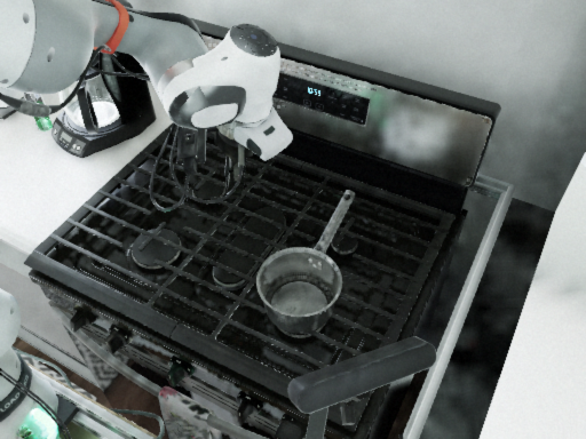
Input: Calculate the distance from the silver pot at (x=292, y=298) to the stove grate at (x=440, y=238).
a: 16.0 centimeters
b: 34.8 centimeters
Output: b: 34.8 centimeters
Input: i need the depth for the silver pot at (x=292, y=298)
a: 107.6 centimeters
b: 26.2 centimeters
c: 53.1 centimeters
Output: a: 107.6 centimeters
Input: Order the spot at (x=40, y=342) and the stove grate at (x=440, y=238) by distance to the camera: which is closest?
a: the spot at (x=40, y=342)
b: the stove grate at (x=440, y=238)
Output: b: the stove grate at (x=440, y=238)
Input: Is the spot at (x=350, y=420) further back in the scene than the spot at (x=332, y=306)?
a: No
b: Yes
Output: a: No
Input: What depth does the camera see the spot at (x=134, y=149) at?
a: 85.6 centimeters
b: 143.3 centimeters
Output: b: 143.3 centimeters
Input: Next: the spot at (x=555, y=86) or the spot at (x=254, y=177), which is closer to the camera?
a: the spot at (x=555, y=86)
b: the spot at (x=254, y=177)
Output: a: the spot at (x=555, y=86)
